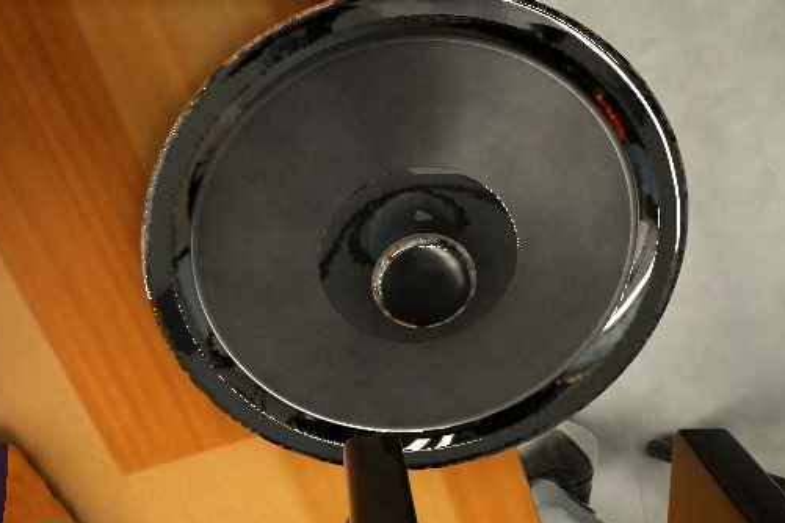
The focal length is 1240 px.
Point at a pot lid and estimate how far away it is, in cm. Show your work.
Pixel: (287, 204)
Endpoints: (141, 235), (687, 235)
Span in pixels = 687 − 141 = 546 px
Physical span ≈ 9.8 cm
Distance = focal length × physical span / span in pixels = 1240 × 9.8 / 546 = 22.3 cm
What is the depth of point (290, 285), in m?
0.224
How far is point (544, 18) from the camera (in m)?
0.201
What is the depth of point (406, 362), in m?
0.235
